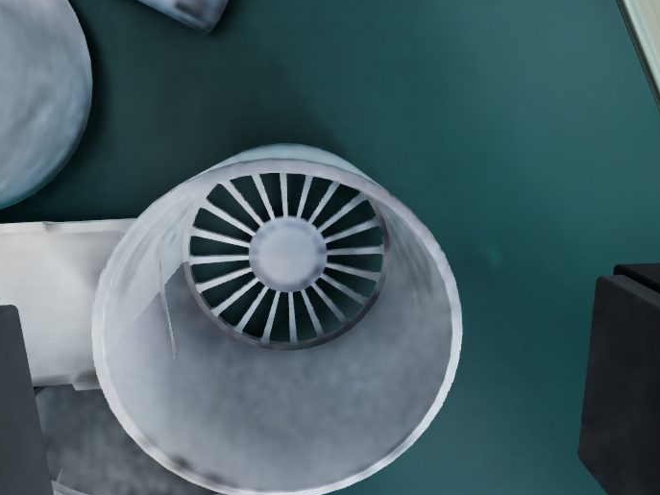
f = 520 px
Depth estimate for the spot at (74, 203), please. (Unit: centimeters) Close to 12 cm.
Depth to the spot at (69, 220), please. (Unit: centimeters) Somewhere near 12 cm.
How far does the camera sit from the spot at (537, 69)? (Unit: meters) The spot at (537, 69) sits about 0.14 m away.
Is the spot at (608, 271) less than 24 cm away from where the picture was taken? Yep.
